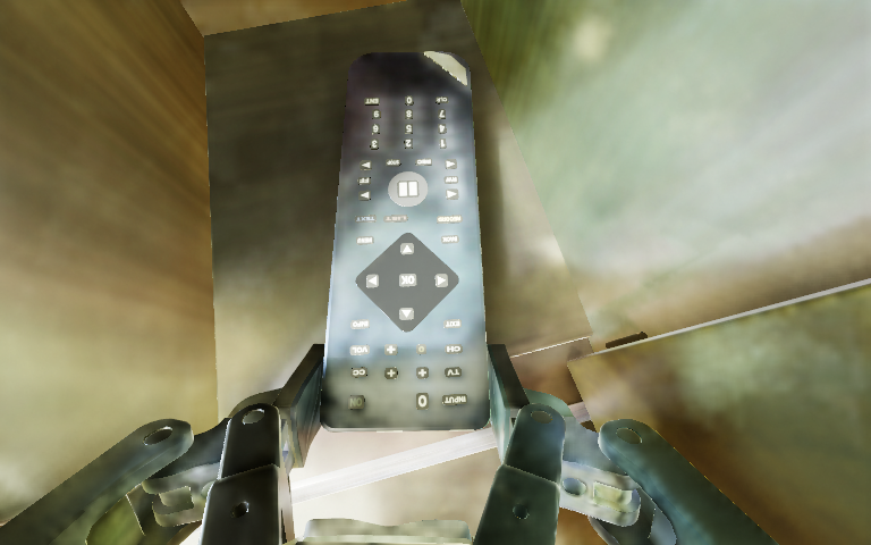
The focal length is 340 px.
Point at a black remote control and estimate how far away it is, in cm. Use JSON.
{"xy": [419, 375], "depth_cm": 11.2}
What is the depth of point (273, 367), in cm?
14.6
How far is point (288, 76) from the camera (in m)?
0.201
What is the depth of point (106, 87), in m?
0.123
